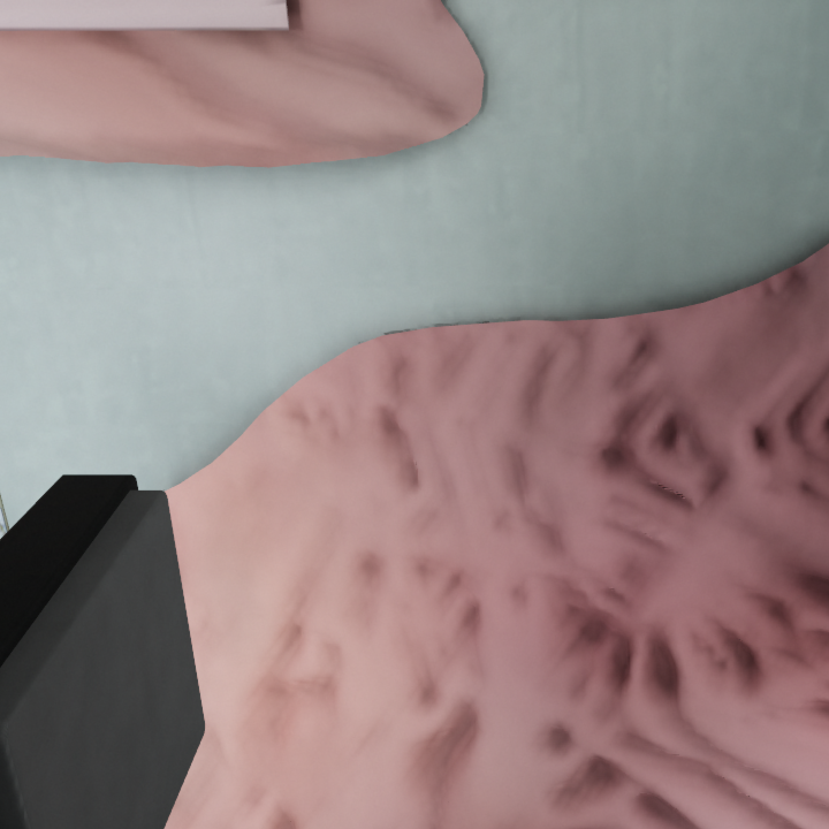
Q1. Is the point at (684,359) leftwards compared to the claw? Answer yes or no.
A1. no

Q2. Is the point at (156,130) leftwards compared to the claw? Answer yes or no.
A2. yes

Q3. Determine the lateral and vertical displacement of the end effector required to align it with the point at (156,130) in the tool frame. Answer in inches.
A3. 3.8 in left and 0.6 in up

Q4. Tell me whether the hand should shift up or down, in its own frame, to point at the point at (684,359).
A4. down

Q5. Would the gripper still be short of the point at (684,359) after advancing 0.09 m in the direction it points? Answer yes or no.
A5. yes

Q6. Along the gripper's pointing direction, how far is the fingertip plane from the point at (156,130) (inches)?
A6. 7.7 in

